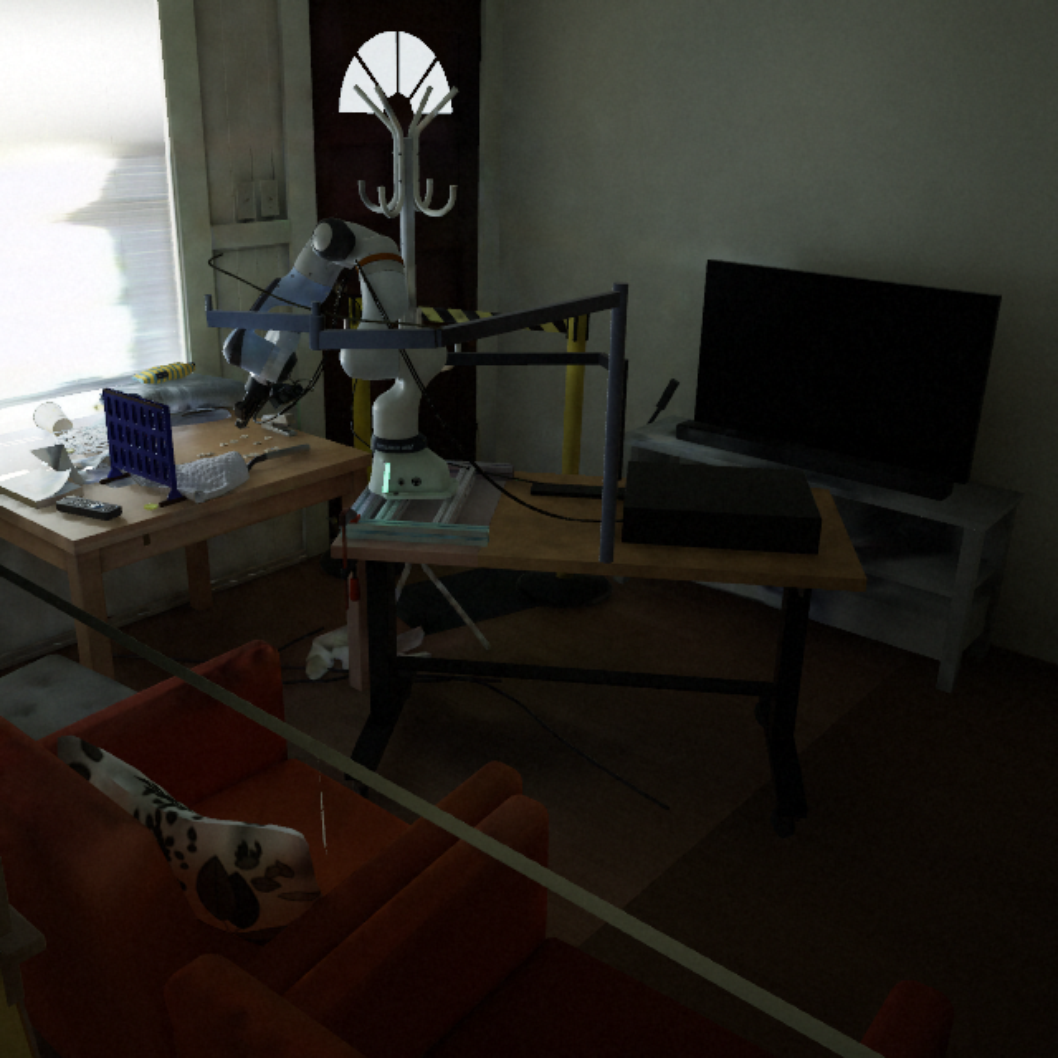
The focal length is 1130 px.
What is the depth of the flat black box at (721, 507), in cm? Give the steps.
True size ≈ 44.9 cm
Edge pixels: (623, 501), (819, 513)
Size in the image = √((819 − 623)² + (513 − 501)²) = 196 px
Distance = focal length × true size / size in the image = 1130 × 44.9 / 196 = 258.9 cm
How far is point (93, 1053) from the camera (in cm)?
165.0
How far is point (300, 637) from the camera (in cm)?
370.6
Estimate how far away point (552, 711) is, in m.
3.324
